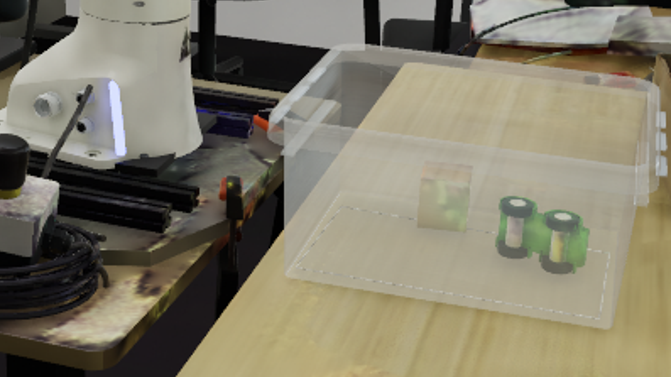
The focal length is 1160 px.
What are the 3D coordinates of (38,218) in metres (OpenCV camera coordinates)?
(-0.237, 0.024, 0.937)

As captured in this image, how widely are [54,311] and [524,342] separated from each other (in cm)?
38.2

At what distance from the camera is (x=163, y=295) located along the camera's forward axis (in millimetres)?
1011

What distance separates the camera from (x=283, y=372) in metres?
0.875

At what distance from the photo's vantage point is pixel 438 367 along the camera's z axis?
2.924 feet

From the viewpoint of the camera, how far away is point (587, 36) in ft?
6.621

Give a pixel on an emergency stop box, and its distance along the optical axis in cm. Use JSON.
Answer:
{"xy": [12, 215], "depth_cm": 93.2}

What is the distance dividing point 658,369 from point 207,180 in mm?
518

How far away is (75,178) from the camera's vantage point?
1.153m

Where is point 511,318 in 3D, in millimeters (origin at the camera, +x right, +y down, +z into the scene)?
(147, 109, 967)

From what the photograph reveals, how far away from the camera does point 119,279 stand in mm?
1031

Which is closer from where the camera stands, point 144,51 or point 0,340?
point 0,340

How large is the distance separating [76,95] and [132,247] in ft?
0.630

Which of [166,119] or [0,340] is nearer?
[0,340]

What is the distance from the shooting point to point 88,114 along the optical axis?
1174 mm

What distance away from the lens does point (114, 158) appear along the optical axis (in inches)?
45.84

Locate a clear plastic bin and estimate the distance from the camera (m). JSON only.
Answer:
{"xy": [518, 234], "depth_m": 0.935}

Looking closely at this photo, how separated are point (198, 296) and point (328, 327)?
174.8cm
